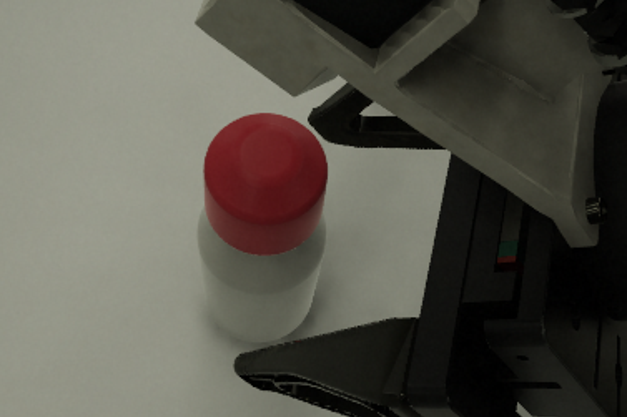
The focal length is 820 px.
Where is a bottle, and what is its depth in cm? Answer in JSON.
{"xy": [273, 221], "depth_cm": 30.8}
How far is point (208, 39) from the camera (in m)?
0.521
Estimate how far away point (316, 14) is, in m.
0.145
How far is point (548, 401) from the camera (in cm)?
18.3
